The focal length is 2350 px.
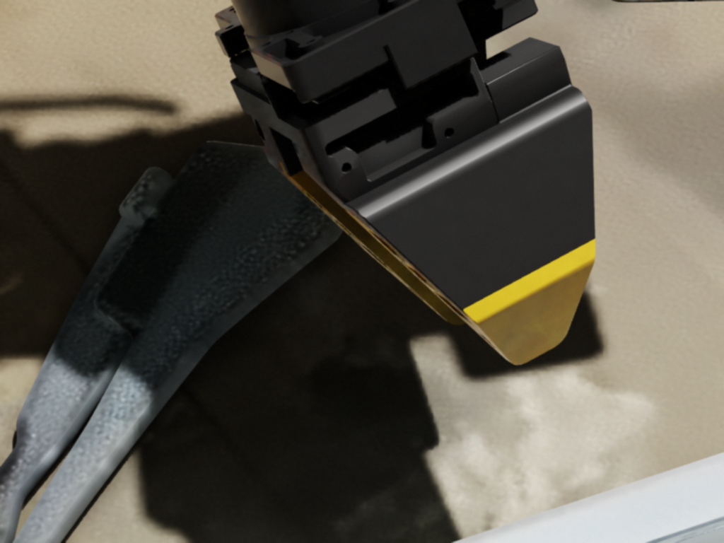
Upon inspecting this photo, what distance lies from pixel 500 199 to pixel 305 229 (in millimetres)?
178

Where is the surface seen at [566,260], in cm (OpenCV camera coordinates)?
(4.8, -0.3, 54.8)

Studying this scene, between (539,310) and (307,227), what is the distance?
166 mm

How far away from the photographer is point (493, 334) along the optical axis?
1.821 ft

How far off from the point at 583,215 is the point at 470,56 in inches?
1.87

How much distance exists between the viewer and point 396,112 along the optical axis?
1.780ft

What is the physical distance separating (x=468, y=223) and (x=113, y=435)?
0.559ft

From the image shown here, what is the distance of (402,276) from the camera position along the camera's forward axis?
616 mm

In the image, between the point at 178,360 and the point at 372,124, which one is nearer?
the point at 372,124

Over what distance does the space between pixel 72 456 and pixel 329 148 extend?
16.5 cm

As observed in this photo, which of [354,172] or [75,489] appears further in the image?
[75,489]

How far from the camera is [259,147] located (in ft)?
2.391

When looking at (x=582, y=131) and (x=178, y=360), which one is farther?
(x=178, y=360)

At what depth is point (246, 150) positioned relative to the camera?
728 mm

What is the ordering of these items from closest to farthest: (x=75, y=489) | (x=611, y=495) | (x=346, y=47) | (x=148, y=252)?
(x=346, y=47) → (x=611, y=495) → (x=75, y=489) → (x=148, y=252)

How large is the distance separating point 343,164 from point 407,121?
0.059 ft

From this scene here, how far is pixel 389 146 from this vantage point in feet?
1.782

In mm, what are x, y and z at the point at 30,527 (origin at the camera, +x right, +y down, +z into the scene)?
(-92, 71, 651)

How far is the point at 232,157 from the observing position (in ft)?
2.381

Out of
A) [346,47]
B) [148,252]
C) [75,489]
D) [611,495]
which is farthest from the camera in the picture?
[148,252]

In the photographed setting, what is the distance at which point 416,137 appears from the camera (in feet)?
1.786

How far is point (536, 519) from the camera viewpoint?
592 millimetres

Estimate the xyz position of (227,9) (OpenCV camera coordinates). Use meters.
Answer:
(-0.035, -0.068, 0.610)
